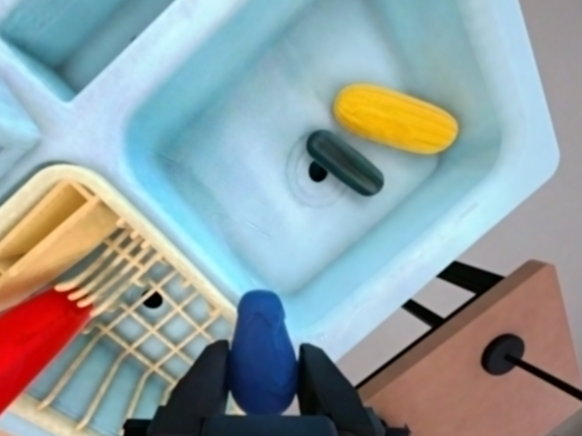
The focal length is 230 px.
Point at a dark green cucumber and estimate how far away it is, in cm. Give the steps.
Pixel: (344, 170)
Opposite edges: (308, 136), (381, 190)
Size in pixels = √((381 - 308)² + (190 - 136)²) = 91 px
Actual size ≈ 6.9 cm
Depth = focal length · actual size / size in pixels = 230 · 6.9 / 91 = 17.4 cm
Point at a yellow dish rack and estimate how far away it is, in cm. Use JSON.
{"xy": [66, 222], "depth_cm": 11.0}
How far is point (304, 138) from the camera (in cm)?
18.2
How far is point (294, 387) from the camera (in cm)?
10.5
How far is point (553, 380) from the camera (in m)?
0.30
